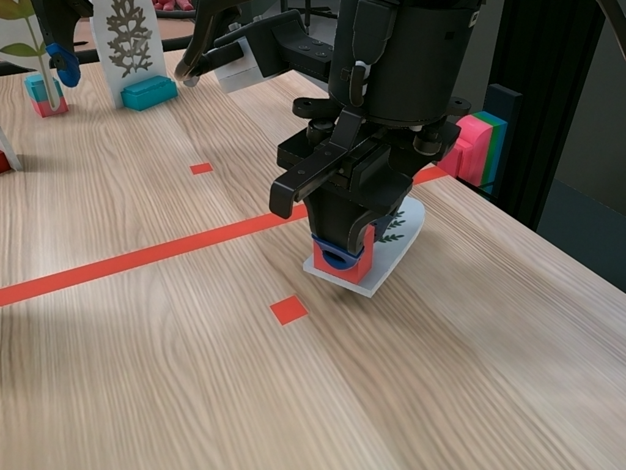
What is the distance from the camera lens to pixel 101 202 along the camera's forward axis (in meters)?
0.43

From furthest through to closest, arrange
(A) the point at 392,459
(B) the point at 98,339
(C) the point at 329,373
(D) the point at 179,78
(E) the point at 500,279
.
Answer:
(E) the point at 500,279 > (B) the point at 98,339 > (C) the point at 329,373 > (A) the point at 392,459 > (D) the point at 179,78

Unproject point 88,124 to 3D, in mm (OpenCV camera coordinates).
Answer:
(-268, -131, 566)

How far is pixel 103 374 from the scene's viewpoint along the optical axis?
10.89 inches

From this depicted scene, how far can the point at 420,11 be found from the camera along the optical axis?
0.17m

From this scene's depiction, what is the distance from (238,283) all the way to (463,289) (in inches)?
6.18

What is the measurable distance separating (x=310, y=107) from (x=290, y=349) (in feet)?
0.48

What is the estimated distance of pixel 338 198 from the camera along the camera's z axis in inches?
9.30

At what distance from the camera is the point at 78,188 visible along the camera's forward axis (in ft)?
1.47

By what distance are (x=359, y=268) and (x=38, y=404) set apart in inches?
7.65

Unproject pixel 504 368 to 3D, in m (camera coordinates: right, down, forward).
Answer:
(0.111, 0.077, 0.275)

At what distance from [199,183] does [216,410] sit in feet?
0.81

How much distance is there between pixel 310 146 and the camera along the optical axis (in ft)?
0.74

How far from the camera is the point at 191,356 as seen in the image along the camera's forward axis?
28.6cm

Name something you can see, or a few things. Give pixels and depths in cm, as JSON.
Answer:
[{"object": "branched leaf white card", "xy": [123, 60], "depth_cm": 58.5}]

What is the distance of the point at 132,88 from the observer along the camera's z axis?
594 mm

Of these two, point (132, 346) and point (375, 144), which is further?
point (132, 346)

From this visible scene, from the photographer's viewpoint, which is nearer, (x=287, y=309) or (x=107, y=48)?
(x=287, y=309)
